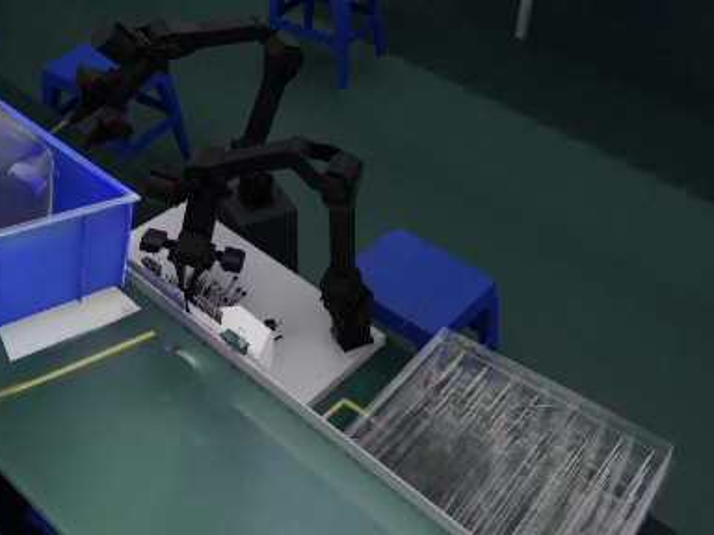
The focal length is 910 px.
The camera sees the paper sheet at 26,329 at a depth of 118 centimeters.
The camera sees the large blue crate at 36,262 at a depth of 117 centimeters.
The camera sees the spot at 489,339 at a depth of 251 centimeters.
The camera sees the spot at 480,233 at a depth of 319 centimeters.
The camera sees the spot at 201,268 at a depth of 164 centimeters.
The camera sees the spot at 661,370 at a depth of 274 centimeters.
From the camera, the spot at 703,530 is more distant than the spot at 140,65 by 67 centimeters.
